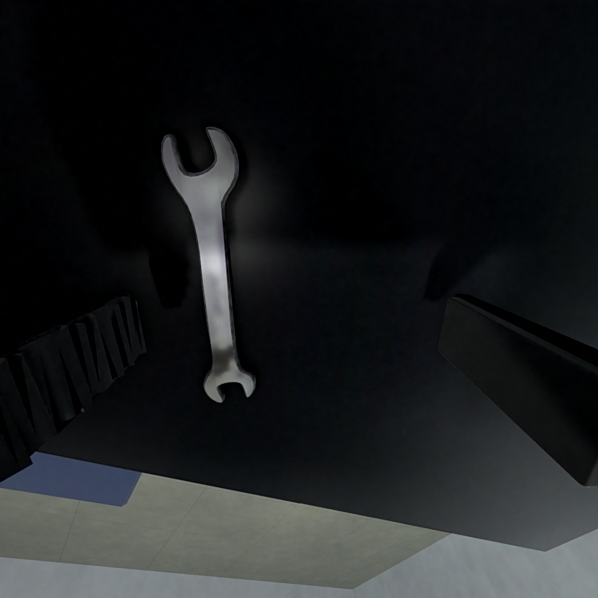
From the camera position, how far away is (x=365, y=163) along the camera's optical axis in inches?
3.25

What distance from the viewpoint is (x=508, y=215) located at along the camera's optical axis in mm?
94

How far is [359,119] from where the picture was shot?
77 millimetres

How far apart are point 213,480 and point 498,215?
20.7cm

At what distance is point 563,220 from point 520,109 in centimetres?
4.5

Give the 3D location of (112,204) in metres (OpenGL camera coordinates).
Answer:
(-0.060, 0.030, -0.084)

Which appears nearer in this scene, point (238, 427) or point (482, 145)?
point (482, 145)

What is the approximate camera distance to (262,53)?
6.8cm

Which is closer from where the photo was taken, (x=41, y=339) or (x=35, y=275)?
(x=41, y=339)

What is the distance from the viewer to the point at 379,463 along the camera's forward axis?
17.1 centimetres

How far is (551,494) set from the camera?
21.1cm

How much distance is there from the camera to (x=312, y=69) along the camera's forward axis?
0.232ft

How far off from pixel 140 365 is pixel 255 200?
3.51 inches

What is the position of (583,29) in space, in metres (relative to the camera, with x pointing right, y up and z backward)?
(0.076, 0.072, -0.070)

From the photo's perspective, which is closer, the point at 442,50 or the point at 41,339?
the point at 41,339

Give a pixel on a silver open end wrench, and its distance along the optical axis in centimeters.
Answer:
[224, 174], 7.7 centimeters

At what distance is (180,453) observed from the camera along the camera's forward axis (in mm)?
151
